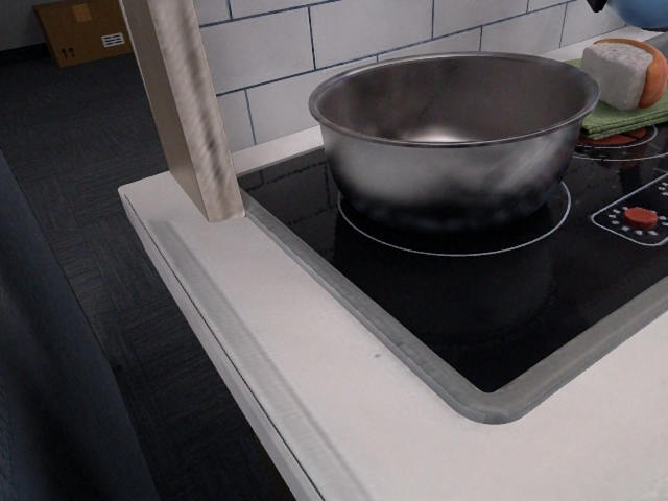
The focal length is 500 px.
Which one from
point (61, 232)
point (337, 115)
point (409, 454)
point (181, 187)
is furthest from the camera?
point (61, 232)

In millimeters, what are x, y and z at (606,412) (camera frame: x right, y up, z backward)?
(76, -45, -138)

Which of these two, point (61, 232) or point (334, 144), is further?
point (61, 232)

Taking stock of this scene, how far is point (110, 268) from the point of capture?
1.350m

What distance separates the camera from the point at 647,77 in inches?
10.65

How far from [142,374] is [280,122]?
0.863 metres

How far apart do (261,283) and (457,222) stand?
3.18 inches

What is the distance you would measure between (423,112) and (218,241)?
5.24 inches

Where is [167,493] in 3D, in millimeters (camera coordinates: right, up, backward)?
(-271, -395, -809)

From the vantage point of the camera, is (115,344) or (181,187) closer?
(181,187)

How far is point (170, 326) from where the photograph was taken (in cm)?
113.9

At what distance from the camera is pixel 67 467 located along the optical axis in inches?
11.16

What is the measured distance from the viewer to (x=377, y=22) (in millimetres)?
325

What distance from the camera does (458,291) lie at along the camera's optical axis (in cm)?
17.9

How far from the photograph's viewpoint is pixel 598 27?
1.494 ft

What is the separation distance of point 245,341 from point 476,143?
0.103 m

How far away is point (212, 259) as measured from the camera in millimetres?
216
